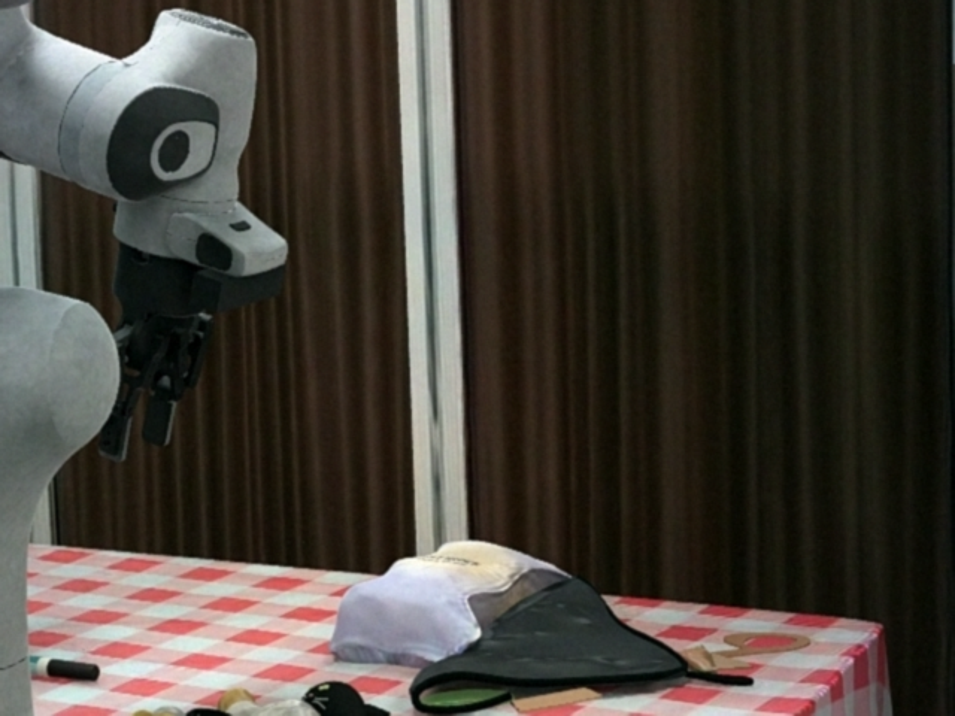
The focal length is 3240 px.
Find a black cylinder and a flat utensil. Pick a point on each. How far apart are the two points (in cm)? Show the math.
Black cylinder: pixel (85, 671), depth ≈ 262.1 cm
Flat utensil: pixel (703, 657), depth ≈ 263.0 cm
Difference across the image ≈ 50.0 cm
Depth difference = 263.0 − 262.1 = 0.9 cm
Straight-line distance = √(difference across the image² + depth difference²) = √(50.0² + 0.9²) = 50.0 cm
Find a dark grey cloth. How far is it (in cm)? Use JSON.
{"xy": [588, 642], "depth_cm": 267.9}
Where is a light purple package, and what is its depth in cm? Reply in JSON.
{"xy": [412, 612], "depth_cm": 265.9}
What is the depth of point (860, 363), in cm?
302.2
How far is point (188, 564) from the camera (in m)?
3.00
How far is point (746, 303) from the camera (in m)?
3.05
